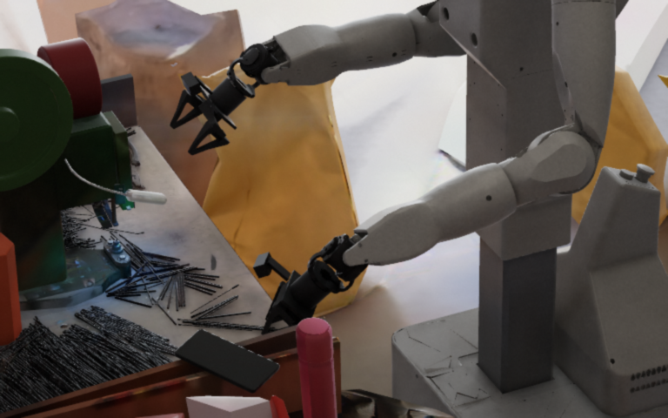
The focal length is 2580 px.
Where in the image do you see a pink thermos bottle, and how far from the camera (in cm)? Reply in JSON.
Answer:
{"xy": [314, 339], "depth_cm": 420.8}

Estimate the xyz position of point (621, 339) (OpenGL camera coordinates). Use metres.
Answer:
(0.582, -0.263, -5.219)

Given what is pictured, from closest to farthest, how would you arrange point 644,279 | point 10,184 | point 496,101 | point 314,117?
point 10,184 → point 496,101 → point 644,279 → point 314,117

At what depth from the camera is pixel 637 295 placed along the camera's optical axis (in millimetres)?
5275

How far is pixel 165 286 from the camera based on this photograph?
474.2 centimetres

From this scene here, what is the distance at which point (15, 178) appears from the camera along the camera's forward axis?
4524 mm

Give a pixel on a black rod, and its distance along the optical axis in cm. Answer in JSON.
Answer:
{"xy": [234, 326], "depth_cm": 462.4}

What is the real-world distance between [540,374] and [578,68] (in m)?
0.957

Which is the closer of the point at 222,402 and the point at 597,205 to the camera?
the point at 222,402

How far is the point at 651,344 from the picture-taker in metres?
5.228

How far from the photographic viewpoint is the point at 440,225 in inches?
177.58

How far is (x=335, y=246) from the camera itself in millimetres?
4486

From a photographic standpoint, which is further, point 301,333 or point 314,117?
point 314,117

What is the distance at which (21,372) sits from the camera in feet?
14.743

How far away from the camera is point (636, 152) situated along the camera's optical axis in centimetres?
613.6

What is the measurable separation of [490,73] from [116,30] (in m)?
1.325

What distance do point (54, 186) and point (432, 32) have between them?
94.4cm

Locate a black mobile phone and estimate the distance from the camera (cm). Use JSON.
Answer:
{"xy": [223, 367], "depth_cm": 430.3}

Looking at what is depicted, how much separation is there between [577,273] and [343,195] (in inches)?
30.25

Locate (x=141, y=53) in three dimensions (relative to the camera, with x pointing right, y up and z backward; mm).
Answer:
(-442, 356, -5911)
